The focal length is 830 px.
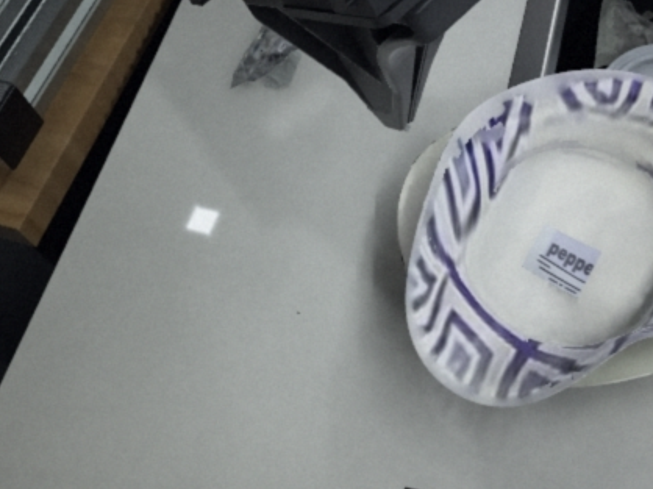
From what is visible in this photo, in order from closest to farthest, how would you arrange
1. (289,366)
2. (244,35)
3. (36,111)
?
1. (289,366)
2. (244,35)
3. (36,111)

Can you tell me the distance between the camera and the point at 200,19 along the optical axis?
0.501 m

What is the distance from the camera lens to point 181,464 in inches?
14.91

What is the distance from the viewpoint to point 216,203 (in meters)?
0.439

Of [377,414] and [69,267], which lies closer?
[377,414]

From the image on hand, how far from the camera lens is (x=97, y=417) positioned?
0.396 metres

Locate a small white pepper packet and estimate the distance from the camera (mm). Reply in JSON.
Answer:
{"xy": [555, 255], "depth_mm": 365}

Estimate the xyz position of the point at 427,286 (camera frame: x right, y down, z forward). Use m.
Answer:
(0.043, 0.018, 0.350)

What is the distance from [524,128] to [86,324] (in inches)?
9.17

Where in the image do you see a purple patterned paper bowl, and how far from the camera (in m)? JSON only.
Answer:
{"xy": [566, 139], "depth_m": 0.381}

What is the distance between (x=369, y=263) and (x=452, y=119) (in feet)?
0.307

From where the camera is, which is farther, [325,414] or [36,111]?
[36,111]

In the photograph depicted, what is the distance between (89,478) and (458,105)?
25.9cm

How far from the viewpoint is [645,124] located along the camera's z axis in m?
0.367

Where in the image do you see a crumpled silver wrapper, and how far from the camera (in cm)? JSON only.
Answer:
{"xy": [280, 50], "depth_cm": 47.0}

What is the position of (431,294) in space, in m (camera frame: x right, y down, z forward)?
(0.045, 0.021, 0.349)

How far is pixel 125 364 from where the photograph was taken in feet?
1.332

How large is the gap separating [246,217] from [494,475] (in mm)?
178

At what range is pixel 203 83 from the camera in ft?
1.568

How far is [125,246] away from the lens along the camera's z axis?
17.20 inches
